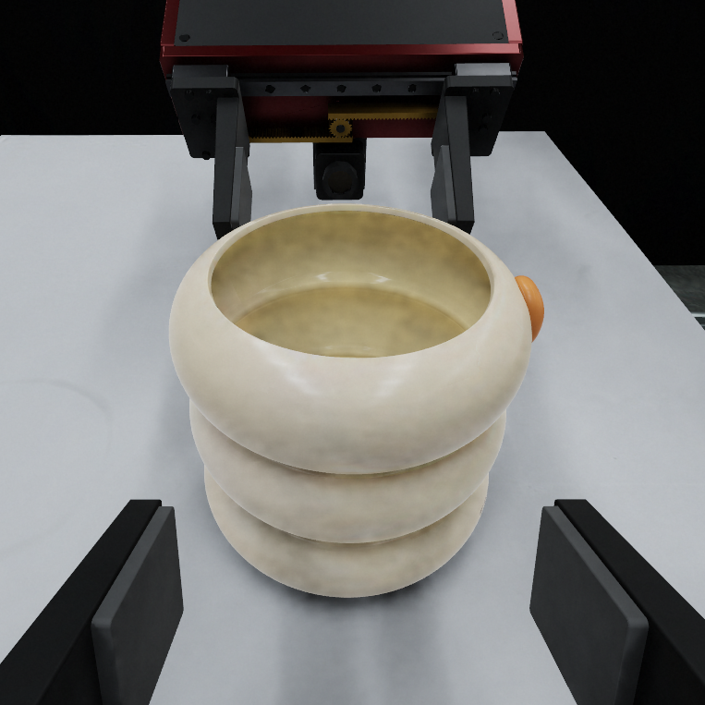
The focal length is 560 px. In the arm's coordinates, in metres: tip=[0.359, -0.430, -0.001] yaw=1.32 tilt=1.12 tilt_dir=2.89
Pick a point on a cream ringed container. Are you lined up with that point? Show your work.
Cream ringed container: pixel (272, 333)
Spot straight below the gripper: (350, 678)
Gap right in the picture ≈ -0.029 m
Gap up in the picture ≈ 0.111 m
Picture right, in the arm's axes = (cos(yaw), sin(yaw)) = (cos(1.32), sin(1.32)) = (0.248, 0.969)
Picture up, in the arm's axes = (-sin(yaw), cos(yaw)) = (-0.969, 0.248)
Move = gap right * picture right + gap up * picture up = -0.029 * (0.248, 0.969) + 0.111 * (-0.969, 0.248) = (-0.115, -0.001) m
Goal = tip + move = (0.359, -0.430) + (-0.115, -0.001) = (0.244, -0.431) m
Distance to move = sqrt((-0.115)^2 + (-0.001)^2) = 0.115 m
Lined up (within 0.02 m)? 0.115 >= 0.02, so no
